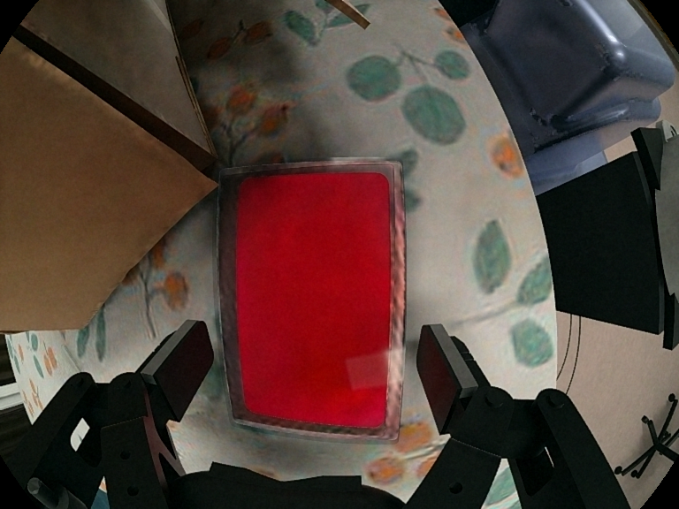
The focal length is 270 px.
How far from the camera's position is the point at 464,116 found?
0.117 m

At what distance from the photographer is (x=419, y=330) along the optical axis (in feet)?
0.377

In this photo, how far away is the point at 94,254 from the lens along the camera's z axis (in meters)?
0.092

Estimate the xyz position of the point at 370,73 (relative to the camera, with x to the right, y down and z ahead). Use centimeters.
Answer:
(1.7, -9.8, 12.4)

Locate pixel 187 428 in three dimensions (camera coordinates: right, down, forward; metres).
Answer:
(-0.094, 0.108, 0.126)

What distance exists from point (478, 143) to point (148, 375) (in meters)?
0.165

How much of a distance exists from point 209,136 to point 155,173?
0.061 meters

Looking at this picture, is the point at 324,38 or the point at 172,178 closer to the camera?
the point at 172,178

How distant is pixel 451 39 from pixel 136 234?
204mm

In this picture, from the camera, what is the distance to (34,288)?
74 mm

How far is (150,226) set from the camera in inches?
4.12

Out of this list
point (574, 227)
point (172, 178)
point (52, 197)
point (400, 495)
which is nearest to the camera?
point (52, 197)

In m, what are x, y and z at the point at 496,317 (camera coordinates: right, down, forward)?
(0.073, 0.030, 0.110)

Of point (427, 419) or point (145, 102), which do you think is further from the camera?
point (427, 419)

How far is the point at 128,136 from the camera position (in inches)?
2.47

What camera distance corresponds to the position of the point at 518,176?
4.42 inches

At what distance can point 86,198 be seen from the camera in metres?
0.068

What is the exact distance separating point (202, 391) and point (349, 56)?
0.680 ft

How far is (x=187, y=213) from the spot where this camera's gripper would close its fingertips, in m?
0.095

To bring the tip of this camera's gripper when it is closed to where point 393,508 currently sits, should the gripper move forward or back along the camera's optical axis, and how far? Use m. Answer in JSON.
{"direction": "back", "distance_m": 0.073}

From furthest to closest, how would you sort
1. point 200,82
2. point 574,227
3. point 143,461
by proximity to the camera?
point 574,227, point 200,82, point 143,461

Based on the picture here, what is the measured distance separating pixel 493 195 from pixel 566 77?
25.6 cm

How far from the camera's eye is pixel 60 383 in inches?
5.90

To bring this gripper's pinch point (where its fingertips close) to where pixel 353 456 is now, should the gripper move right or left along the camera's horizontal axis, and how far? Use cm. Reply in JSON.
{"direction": "right", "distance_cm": 1.8}

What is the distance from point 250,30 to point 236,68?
38 millimetres

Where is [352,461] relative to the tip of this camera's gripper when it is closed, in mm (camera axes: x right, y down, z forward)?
(18, 77, 9)
